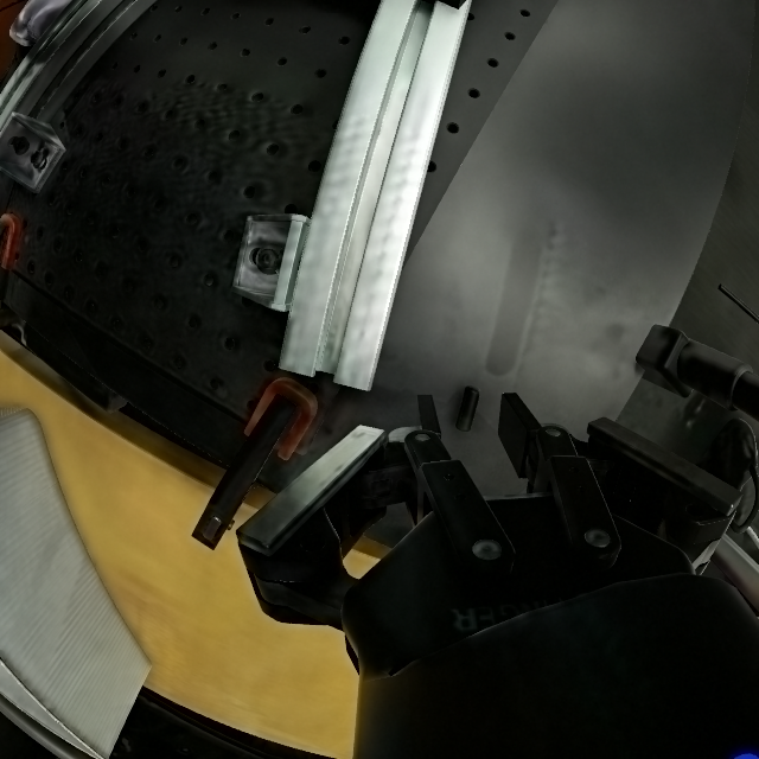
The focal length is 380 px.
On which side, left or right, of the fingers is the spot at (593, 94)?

right

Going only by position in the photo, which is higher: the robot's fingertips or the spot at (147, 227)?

the spot at (147, 227)

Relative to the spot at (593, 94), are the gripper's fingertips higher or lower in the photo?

lower

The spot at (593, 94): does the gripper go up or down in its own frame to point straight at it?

up

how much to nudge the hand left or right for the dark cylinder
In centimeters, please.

0.9 centimeters right

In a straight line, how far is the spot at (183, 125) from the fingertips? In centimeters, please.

21.8 centimeters

